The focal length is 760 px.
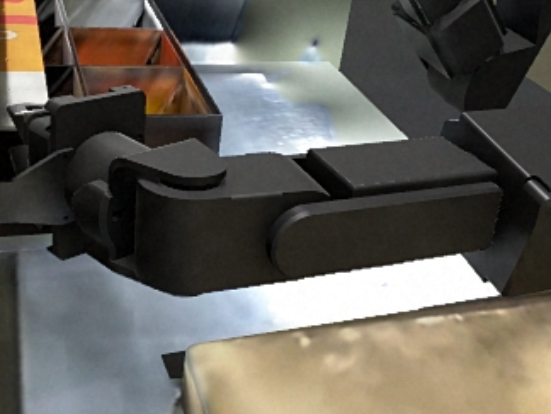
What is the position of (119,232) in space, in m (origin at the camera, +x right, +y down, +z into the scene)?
(-0.088, 0.014, 0.436)

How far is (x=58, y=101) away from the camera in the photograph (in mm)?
439

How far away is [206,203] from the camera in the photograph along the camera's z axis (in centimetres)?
39.4

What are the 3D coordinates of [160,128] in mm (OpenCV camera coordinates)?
(-91, -62, 602)

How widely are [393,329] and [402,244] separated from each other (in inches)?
3.53

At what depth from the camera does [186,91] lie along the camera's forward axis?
69.2 centimetres

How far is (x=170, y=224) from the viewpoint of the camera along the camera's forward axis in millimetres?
398

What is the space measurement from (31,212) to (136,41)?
37.5 cm

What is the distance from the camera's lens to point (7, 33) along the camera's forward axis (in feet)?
2.30

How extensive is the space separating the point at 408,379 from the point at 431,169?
12.9cm

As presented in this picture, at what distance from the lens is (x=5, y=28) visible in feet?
2.34

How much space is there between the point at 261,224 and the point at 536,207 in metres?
0.16

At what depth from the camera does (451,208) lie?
17.62 inches

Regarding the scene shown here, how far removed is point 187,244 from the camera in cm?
40.2

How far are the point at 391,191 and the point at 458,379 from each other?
13.1 centimetres

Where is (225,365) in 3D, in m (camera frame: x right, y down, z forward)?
(-0.030, 0.094, 0.461)

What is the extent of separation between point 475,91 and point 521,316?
0.43m

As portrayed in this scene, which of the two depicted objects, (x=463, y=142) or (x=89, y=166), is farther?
(x=463, y=142)

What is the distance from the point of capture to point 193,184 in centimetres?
39.8
